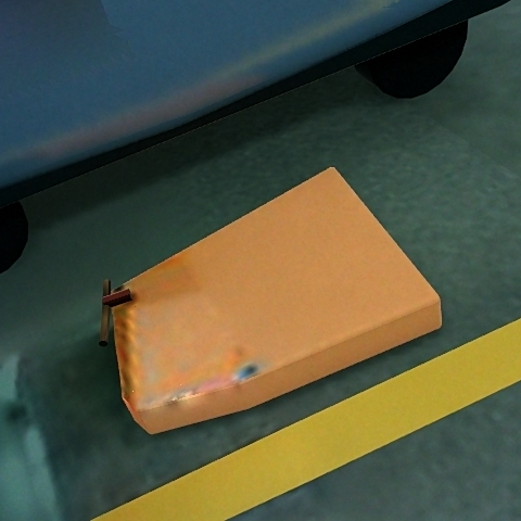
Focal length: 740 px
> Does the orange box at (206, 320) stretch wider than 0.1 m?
Yes
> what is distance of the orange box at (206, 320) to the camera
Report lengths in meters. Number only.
0.553
